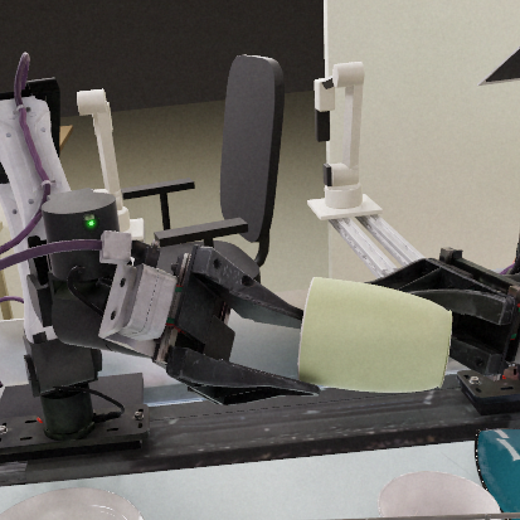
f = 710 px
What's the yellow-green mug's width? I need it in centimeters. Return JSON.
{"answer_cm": 10.3}
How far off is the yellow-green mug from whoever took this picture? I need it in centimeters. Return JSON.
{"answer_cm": 50.6}
